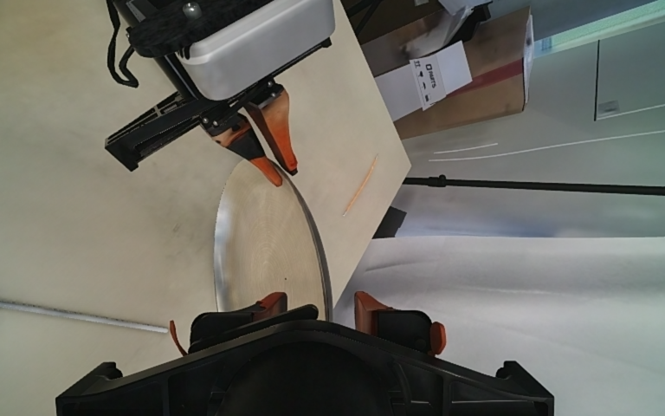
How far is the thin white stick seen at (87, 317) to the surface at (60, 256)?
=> 7.5 cm
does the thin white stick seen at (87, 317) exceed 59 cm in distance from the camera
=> nope
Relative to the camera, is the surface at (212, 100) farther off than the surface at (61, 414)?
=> yep
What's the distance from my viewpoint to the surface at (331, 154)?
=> 60.1 cm
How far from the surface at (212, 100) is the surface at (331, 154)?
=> 44.6 cm
